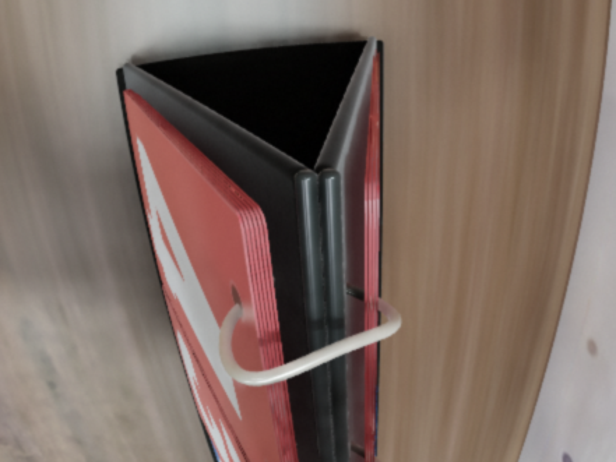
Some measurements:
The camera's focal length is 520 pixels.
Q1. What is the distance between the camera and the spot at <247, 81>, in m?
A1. 0.196 m

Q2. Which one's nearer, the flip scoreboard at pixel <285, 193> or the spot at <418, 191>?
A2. the flip scoreboard at pixel <285, 193>

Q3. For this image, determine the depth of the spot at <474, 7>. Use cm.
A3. 21.6 cm

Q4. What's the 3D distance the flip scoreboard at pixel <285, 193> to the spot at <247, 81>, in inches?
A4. 5.4 in

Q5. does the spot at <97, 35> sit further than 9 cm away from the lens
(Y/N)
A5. Y

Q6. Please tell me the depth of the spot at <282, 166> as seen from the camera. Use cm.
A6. 7.1 cm

